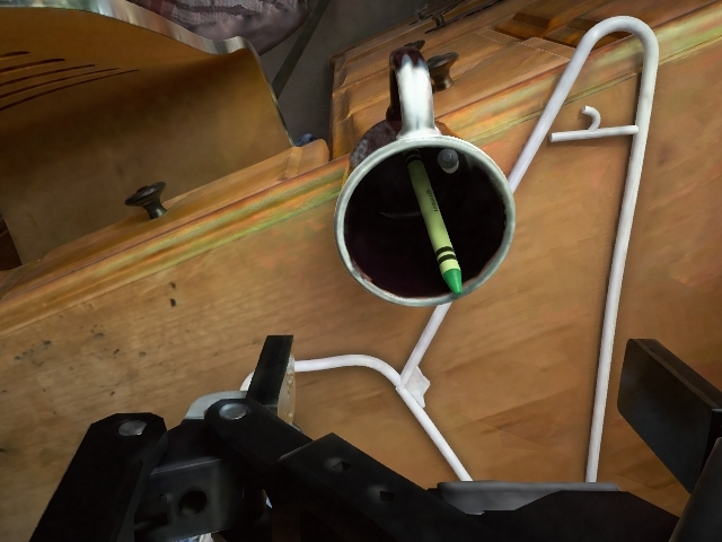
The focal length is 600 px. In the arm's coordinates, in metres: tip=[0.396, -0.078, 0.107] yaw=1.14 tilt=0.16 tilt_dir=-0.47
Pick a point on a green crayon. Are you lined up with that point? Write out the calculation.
Green crayon: pixel (425, 193)
Where the gripper would land: (398, 180)
Gap right in the picture ≈ 0.009 m
Gap up in the picture ≈ 0.004 m
Picture right, in the arm's axes = (cos(yaw), sin(yaw)) = (cos(1.14), sin(1.14)) = (0.418, 0.909)
Picture up, in the arm's axes = (-sin(yaw), cos(yaw)) = (-0.909, 0.418)
Move = gap right × picture right + gap up × picture up = 0.009 × (0.418, 0.909) + 0.004 × (-0.909, 0.418) = (0.000, 0.010) m
New position = tip + move = (0.396, -0.078) + (0.000, 0.010) = (0.396, -0.068) m
Length of the move = √(0.000² + 0.010²) = 0.010 m
Lined up (within 0.02 m)? 0.010 < 0.02, so yes
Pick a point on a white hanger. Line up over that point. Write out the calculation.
White hanger: pixel (596, 429)
Where the gripper would land: (398, 180)
Gap right in the picture ≈ 0.141 m
Gap up in the picture ≈ -0.168 m
Picture right, in the arm's axes = (cos(yaw), sin(yaw)) = (cos(1.14), sin(1.14)) = (0.418, 0.909)
Picture up, in the arm's axes = (-sin(yaw), cos(yaw)) = (-0.909, 0.418)
Move = gap right × picture right + gap up × picture up = 0.141 × (0.418, 0.909) + (-0.168) × (-0.909, 0.418) = (0.212, 0.058) m
New position = tip + move = (0.396, -0.078) + (0.212, 0.058) = (0.608, -0.020) m
Length of the move = √(0.212² + 0.058²) = 0.220 m
Lined up to begin with (within 0.02 m)? 0.220 ≥ 0.02, so no
